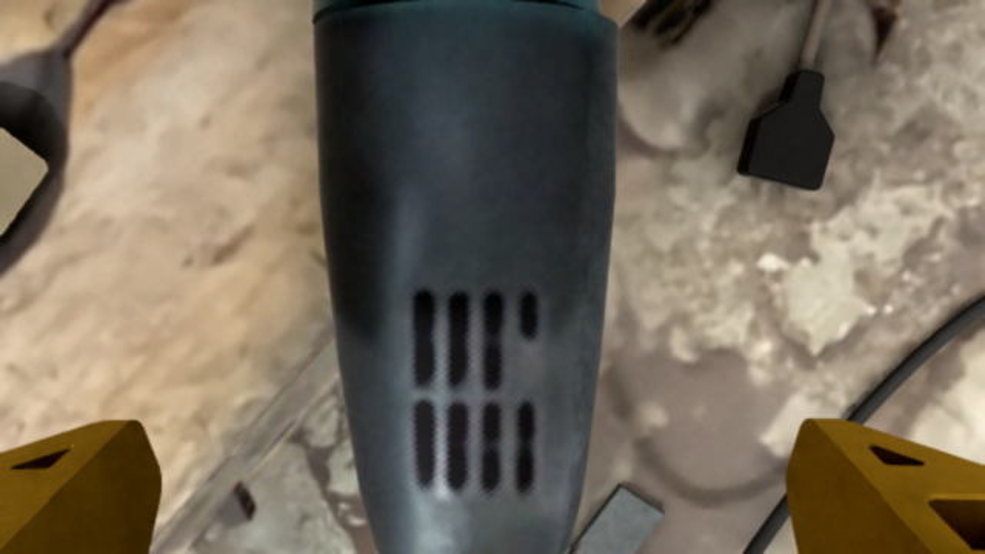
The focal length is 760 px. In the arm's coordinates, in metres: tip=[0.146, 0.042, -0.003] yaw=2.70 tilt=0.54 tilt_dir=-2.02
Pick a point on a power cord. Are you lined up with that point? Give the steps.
Power cord: pixel (882, 397)
Going straight down, the gripper lands at: (477, 375)
Offset right in the image ~ 0.178 m
Offset up in the image ~ -0.055 m
Image right, in the arm's axes = (cos(yaw), sin(yaw)) = (cos(2.70), sin(2.70)) = (-0.904, 0.427)
Image up, in the arm's axes = (-sin(yaw), cos(yaw)) = (-0.427, -0.904)
Move = offset right * image right + offset up * image up = 0.178 * (-0.904, 0.427) + (-0.055) * (-0.427, -0.904) = (-0.137, 0.126) m
New position = tip + move = (0.146, 0.042) + (-0.137, 0.126) = (0.009, 0.168) m
Distance to move = sqrt((-0.137)**2 + 0.126**2) = 0.186 m
Lined up (within 0.02 m)? 0.186 >= 0.02, so no
